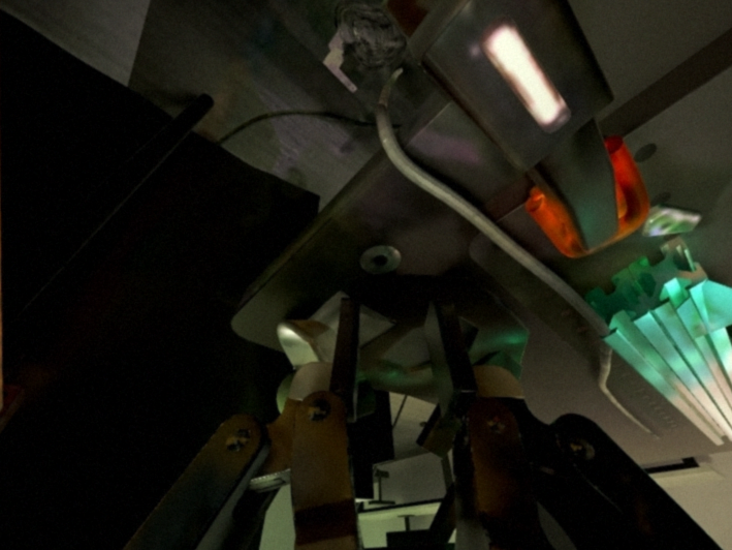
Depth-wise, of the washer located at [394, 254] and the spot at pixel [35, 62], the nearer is the washer located at [394, 254].
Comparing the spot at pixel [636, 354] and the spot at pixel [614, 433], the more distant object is the spot at pixel [614, 433].
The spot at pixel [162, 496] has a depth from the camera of forty-one centimetres.
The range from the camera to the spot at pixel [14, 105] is fifty-eight centimetres.
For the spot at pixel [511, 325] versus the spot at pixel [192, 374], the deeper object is the spot at pixel [192, 374].
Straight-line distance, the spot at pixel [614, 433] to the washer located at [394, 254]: fifty centimetres.
